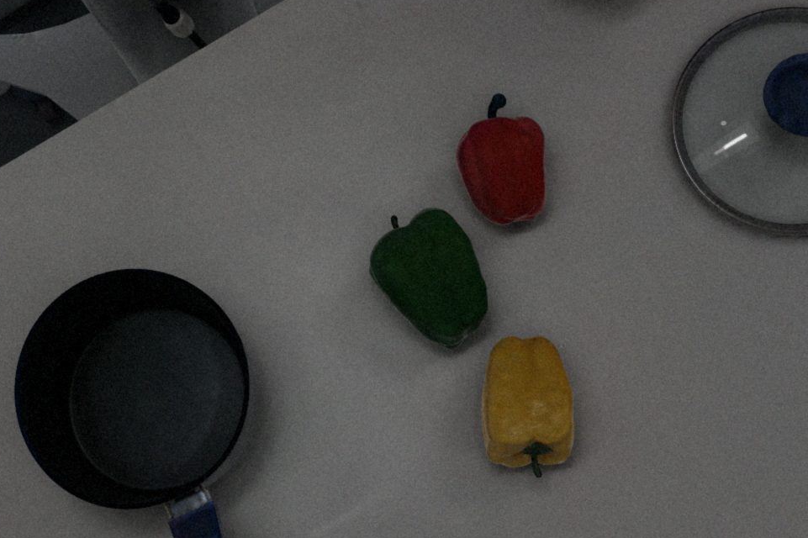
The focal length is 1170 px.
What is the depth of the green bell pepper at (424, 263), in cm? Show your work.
Real size ~ 9.2 cm
Opposite edges: (391, 230), (482, 321)
Apparent size = sqrt((482 - 391)**2 + (321 - 230)**2) = 129 px
Distance from the camera = focal length * real size / apparent size = 1170 * 9.2 / 129 = 83.4 cm
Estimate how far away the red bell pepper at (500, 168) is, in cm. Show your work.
Real size ~ 9.6 cm
Opposite edges: (497, 93), (503, 225)
Apparent size = sqrt((503 - 497)**2 + (225 - 93)**2) = 132 px
Distance from the camera = focal length * real size / apparent size = 1170 * 9.6 / 132 = 85.1 cm
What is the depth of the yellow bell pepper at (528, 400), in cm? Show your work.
Real size ~ 9.2 cm
Opposite edges: (528, 337), (528, 463)
Apparent size = 463 - 337 = 126 px
Distance from the camera = focal length * real size / apparent size = 1170 * 9.2 / 126 = 85.4 cm
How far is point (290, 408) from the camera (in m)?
0.899
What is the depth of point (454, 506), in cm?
87.4
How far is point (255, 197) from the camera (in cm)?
92.2
